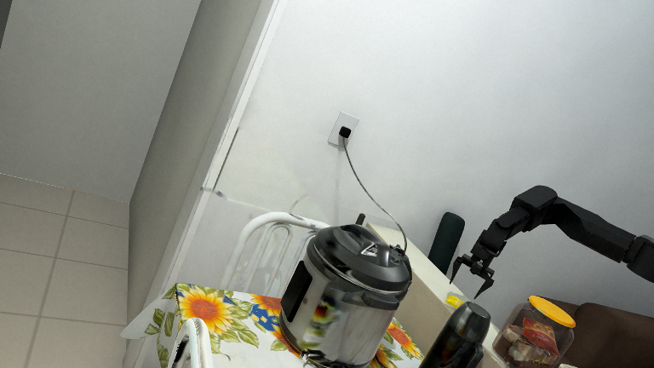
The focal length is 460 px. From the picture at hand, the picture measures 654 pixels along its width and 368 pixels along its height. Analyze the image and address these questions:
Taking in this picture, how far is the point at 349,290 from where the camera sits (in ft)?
3.490

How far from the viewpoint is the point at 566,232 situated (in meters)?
1.510

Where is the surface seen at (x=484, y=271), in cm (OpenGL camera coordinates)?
(46.5, -25.9, -135.4)

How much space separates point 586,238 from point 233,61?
1.330 m

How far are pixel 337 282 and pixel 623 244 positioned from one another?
2.998ft

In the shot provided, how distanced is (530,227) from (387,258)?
626 millimetres

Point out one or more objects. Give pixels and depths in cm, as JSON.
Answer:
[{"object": "steel pressure cooker", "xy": [315, 325], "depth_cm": 110.1}, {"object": "pressure cooker lid", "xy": [367, 256], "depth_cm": 109.6}, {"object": "white chair", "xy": [289, 218], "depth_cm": 140.0}]

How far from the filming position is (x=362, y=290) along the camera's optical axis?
1061mm

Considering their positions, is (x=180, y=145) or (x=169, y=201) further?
(x=180, y=145)

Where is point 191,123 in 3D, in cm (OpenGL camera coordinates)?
(-60.6, 26.8, -203.9)

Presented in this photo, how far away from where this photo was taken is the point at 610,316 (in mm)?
2266

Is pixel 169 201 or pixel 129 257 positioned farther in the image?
pixel 129 257

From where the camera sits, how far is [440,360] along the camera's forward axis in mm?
1185

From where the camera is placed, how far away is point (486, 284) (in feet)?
4.435

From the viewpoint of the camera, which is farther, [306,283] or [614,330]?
[614,330]

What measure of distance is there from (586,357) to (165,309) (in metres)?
2.105

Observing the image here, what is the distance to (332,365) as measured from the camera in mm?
1111

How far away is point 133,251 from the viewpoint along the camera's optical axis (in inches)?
96.94
